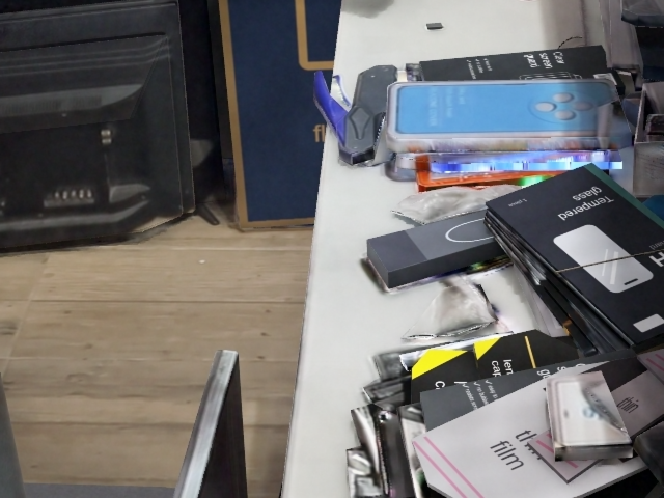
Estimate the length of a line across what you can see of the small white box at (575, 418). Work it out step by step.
Real size ≈ 4.3 cm
Endpoints: (549, 422), (619, 413)
Apparent size = √((619 - 549)² + (422 - 413)²) = 71 px
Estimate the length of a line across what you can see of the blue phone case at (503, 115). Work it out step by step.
Real size ≈ 19.8 cm
Endpoints: (385, 117), (624, 113)
Apparent size = √((624 - 385)² + (117 - 113)²) = 239 px
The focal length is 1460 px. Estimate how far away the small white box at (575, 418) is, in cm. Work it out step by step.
Depth = focal length × real size / apparent size = 1460 × 4.3 / 71 = 88.4 cm
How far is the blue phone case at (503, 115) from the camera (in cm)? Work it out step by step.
Depth = focal length × real size / apparent size = 1460 × 19.8 / 239 = 121.0 cm
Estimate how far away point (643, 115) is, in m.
1.227
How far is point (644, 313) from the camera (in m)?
0.989
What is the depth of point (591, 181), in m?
1.125
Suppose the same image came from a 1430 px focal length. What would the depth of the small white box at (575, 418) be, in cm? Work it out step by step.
Depth = focal length × real size / apparent size = 1430 × 4.3 / 71 = 86.6 cm
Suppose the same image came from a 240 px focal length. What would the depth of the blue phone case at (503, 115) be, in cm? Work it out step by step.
Depth = focal length × real size / apparent size = 240 × 19.8 / 239 = 19.9 cm
